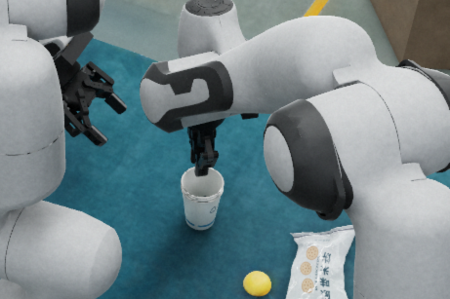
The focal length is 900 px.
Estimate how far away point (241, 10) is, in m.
3.198
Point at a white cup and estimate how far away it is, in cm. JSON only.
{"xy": [203, 214], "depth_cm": 156.1}
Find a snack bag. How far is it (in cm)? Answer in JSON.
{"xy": [314, 275], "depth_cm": 149.4}
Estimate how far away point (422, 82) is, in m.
0.890
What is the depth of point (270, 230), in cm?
160.0
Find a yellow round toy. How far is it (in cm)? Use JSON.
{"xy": [255, 286], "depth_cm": 149.5}
